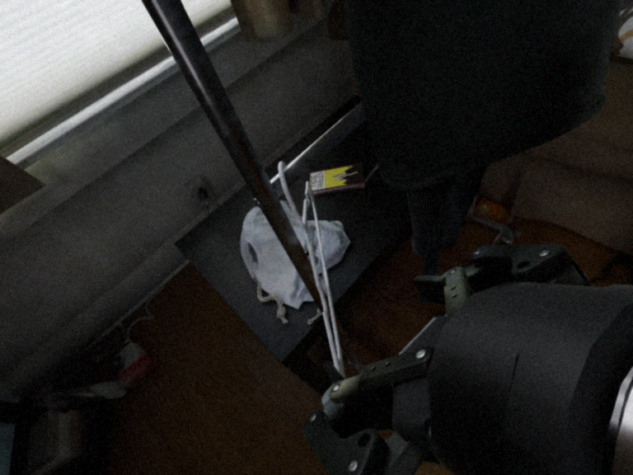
From the camera's viewpoint, the farther of the clothes hanger at column 325, row 315 and the book at column 325, row 181 is the book.
From the lens, the metal clothes rack at column 166, row 11 is about 20 centimetres away.
The depth of the thick twisted rope at column 282, row 313 is 69 centimetres.
From where the picture was taken, the point at column 408, row 242 is about 127 centimetres away.
As for the point at column 527, row 255 and the point at column 297, row 450, the farther away is the point at column 297, row 450.
Comparing the point at column 46, row 300 and the point at column 527, row 5, the more distant object is the point at column 46, row 300.
The camera's distance to the point at column 56, row 336 comes out to 122 centimetres.
